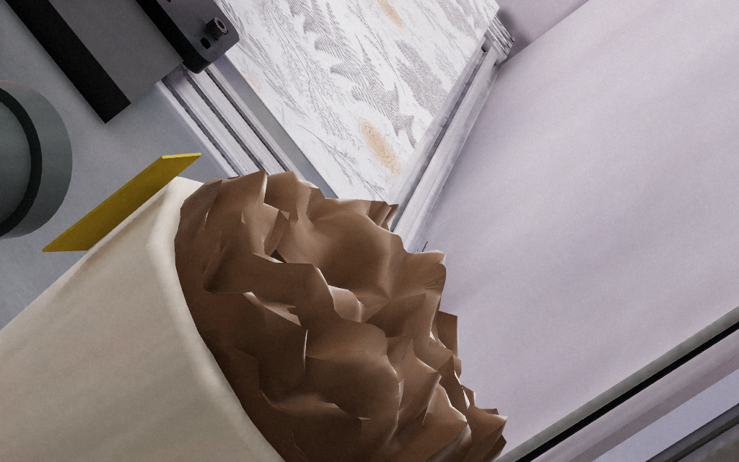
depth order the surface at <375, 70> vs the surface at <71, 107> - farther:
surface at <375, 70>
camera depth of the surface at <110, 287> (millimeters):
517
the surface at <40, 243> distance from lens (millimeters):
710
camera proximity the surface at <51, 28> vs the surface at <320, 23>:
surface at <51, 28>
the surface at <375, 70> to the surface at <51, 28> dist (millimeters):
429
